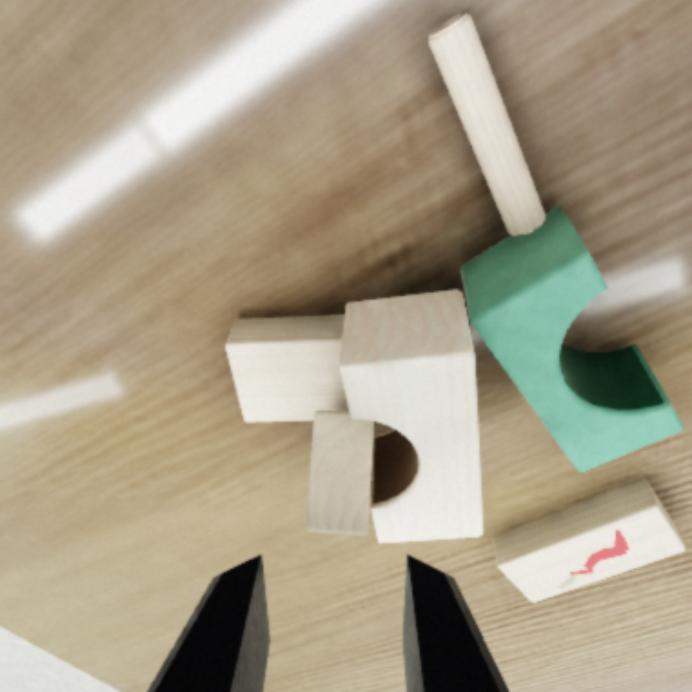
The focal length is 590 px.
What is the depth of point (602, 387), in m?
0.154
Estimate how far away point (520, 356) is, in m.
0.137
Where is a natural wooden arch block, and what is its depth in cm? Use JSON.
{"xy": [429, 456], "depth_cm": 13.9}
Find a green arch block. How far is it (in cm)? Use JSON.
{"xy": [536, 291], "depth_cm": 12.6}
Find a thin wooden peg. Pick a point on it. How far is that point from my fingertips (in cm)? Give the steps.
Where the fingertips would meet: pixel (335, 598), depth ≈ 12.4 cm
Thin wooden peg: pixel (522, 218), depth ≈ 13.6 cm
Ahead = object depth − fingertip depth = 13.6 − 12.4 = 1.2 cm
Right of the fingertips ≈ 4.3 cm
Down from the fingertips ≈ -8.3 cm
Total distance = √(ahead² + right² + down²) = √(1.2² + 4.3² + (-8.3)²) = 9.4 cm
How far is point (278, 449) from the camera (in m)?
0.199
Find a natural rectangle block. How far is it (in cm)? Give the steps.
Location: (342, 514)
Edge pixels: (336, 533), (343, 412)
Span in the image = √((343 − 336)² + (533 − 412)²) = 121 px
Actual span ≈ 2.7 cm
Depth = focal length × actual span / span in the image = 590 × 2.7 / 121 = 13.2 cm
